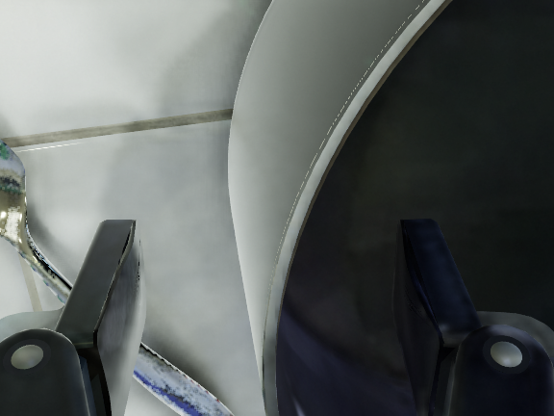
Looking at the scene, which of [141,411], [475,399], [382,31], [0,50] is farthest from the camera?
[141,411]

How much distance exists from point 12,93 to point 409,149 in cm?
10.7

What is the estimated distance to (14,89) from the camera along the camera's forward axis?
0.189 metres

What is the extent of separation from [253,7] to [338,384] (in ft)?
0.363

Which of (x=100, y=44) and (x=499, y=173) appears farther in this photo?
(x=499, y=173)

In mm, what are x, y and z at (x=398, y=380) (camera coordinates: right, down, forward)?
(40, 56, 246)

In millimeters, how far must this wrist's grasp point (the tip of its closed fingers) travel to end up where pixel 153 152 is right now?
70

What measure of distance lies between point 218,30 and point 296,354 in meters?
0.090

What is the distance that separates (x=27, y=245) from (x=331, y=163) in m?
0.113

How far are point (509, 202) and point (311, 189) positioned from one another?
0.410 ft

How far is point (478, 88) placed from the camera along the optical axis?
0.206m

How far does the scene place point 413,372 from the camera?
12.4 centimetres

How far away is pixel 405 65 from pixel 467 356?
4.62 inches

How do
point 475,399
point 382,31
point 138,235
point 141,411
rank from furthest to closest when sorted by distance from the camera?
1. point 141,411
2. point 138,235
3. point 382,31
4. point 475,399

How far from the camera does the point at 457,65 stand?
0.662ft

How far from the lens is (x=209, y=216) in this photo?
8.41 inches

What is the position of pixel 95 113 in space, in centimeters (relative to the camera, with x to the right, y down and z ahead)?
(-4.7, -2.5, 19.5)

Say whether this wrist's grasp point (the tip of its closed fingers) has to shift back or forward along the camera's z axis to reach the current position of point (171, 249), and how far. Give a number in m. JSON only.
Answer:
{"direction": "forward", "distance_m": 0.072}

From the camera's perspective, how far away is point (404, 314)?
12.9 cm

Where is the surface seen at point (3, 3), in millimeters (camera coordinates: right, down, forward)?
(-66, -49, 180)

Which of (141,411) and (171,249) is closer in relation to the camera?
(171,249)

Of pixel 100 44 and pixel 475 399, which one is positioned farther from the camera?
pixel 100 44

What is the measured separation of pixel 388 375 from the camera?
245 mm

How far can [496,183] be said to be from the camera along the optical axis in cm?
22.0

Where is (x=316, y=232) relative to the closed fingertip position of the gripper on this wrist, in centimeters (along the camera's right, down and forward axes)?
(1.3, -0.2, 7.3)

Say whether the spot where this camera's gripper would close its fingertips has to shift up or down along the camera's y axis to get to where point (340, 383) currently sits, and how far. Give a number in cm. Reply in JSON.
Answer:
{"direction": "down", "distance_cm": 4.3}

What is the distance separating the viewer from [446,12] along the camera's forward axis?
195 mm
